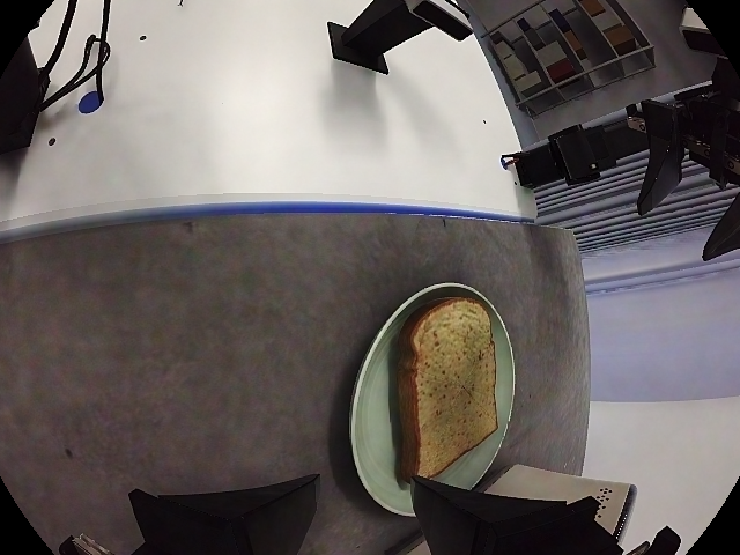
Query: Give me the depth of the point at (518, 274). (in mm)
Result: about 350 millimetres
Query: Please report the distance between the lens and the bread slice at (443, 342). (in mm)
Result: about 203 millimetres
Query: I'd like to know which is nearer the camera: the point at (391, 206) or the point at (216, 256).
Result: the point at (216, 256)
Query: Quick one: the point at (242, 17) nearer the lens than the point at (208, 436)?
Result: no
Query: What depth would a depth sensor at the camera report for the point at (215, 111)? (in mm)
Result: about 151 millimetres
